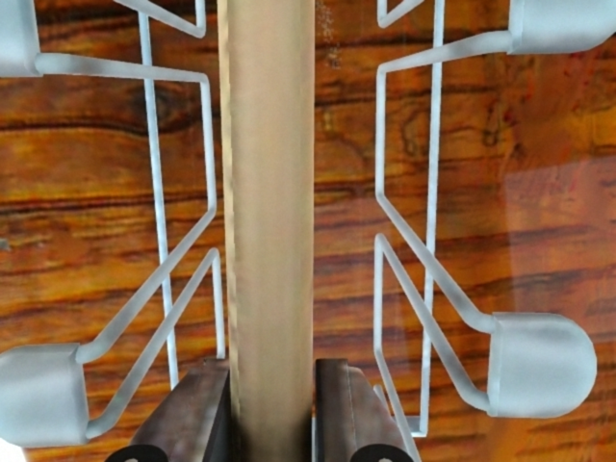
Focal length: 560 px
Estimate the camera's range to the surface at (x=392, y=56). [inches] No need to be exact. 11in
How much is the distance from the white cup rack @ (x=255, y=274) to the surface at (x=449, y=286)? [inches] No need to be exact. 3in
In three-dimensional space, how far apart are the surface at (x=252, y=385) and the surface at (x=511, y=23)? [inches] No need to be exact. 3in
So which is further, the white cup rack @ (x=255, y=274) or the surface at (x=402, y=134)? the surface at (x=402, y=134)
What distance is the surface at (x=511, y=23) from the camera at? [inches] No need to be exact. 4in
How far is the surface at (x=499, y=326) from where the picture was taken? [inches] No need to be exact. 5in
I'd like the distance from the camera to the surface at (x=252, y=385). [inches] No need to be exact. 4in
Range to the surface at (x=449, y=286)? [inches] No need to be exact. 5in
